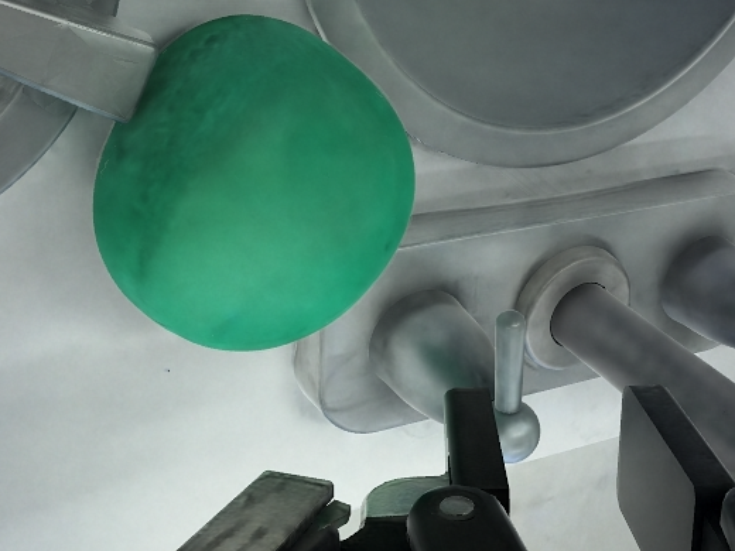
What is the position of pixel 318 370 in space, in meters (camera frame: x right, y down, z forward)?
(-0.013, 0.025, 0.266)

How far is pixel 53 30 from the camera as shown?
0.615 ft

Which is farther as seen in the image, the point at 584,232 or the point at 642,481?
the point at 584,232

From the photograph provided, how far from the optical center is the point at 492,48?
1.000 ft

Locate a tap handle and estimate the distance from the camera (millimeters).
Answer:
[707,305], 296 millimeters

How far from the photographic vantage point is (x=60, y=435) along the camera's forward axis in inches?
10.13

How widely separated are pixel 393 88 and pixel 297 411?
0.096m

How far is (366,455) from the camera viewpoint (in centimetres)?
30.7

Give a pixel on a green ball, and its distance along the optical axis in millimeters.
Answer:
[276,117], 189 millimeters

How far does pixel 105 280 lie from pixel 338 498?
0.108 metres

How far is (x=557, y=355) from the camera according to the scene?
0.964ft

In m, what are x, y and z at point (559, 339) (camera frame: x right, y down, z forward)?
(0.054, 0.018, 0.287)

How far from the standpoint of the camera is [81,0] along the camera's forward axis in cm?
20.1

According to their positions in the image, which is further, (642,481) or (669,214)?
(669,214)

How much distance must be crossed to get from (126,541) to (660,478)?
17.9cm

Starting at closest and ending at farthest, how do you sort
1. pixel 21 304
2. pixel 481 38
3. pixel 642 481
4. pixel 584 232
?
pixel 642 481 → pixel 21 304 → pixel 584 232 → pixel 481 38

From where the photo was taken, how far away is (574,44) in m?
0.309

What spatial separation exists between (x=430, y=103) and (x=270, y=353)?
7.9 centimetres

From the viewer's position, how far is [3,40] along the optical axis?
18.5 cm
